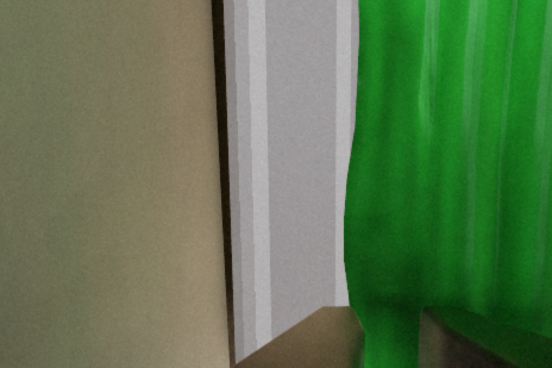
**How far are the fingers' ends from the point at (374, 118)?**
about 2.6 centimeters

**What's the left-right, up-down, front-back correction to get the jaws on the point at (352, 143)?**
left by 0.4 centimeters, up by 2.1 centimeters, forward by 1.0 centimeters

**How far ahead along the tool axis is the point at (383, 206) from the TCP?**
about 0.9 centimeters

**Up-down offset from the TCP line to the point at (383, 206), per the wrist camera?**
up by 1.3 centimeters

